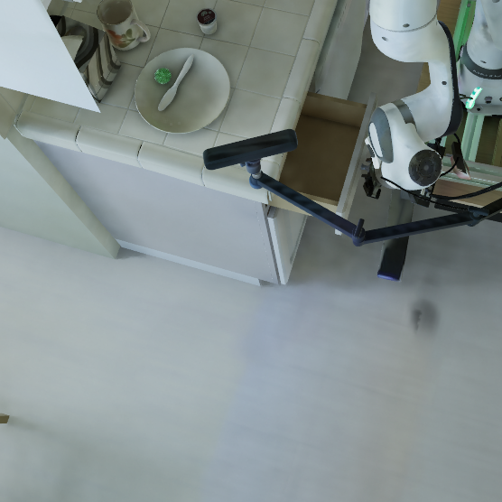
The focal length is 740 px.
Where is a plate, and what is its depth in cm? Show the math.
Pixel: (201, 89)
Endpoints: (134, 90), (230, 90)
Apparent size = 230 - 134 = 96 px
Real size: about 21.6 cm
Depth = focal length * real size / apparent size = 740 * 21.6 / 96 = 166.5 cm
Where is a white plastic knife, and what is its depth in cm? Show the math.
Pixel: (164, 100)
Endpoints: (159, 110), (194, 57)
Apparent size = sqrt((194 - 159)^2 + (110 - 57)^2) = 64 px
Real size: about 14.7 cm
Depth = focal length * real size / apparent size = 740 * 14.7 / 64 = 170.0 cm
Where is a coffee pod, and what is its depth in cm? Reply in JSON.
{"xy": [210, 23], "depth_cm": 167.5}
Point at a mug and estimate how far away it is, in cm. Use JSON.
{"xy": [128, 27], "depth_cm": 165.6}
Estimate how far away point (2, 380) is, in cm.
248.5
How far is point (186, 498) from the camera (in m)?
2.313
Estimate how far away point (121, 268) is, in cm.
256.2
